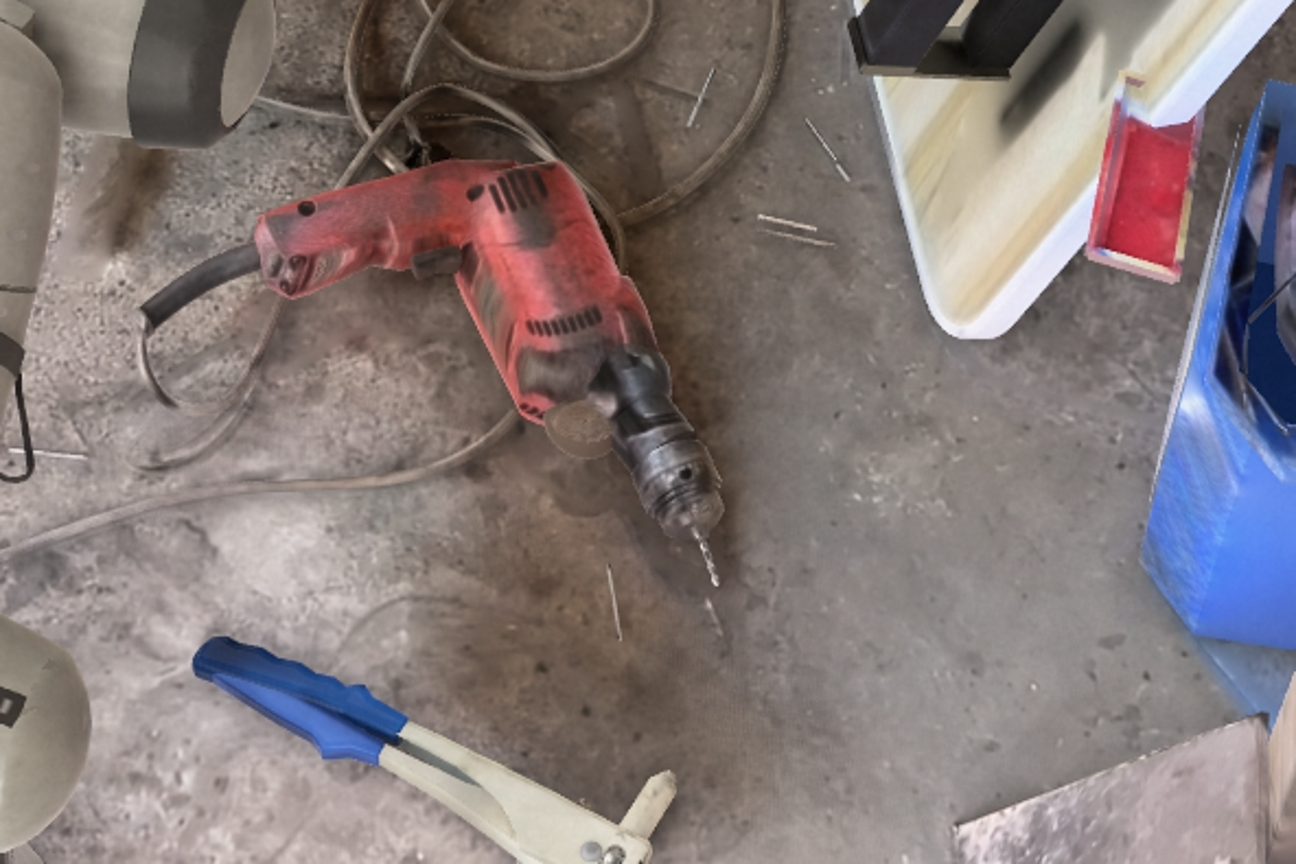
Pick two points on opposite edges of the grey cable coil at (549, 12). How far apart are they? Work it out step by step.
True size ≈ 13.6 cm
Opposite edges: (422, 11), (656, 14)
Size in pixels = sqrt((656 - 422)^2 + (14 - 11)^2) = 234 px
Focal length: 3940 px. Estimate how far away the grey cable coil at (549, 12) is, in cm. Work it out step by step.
Distance from the camera = focal length * true size / size in pixels = 3940 * 13.6 / 234 = 229.0 cm
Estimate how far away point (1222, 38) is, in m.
1.93
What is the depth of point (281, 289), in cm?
216.7
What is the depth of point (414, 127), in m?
2.26
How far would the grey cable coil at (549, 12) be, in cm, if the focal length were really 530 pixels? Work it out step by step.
Distance from the camera = focal length * true size / size in pixels = 530 * 13.6 / 234 = 30.8 cm
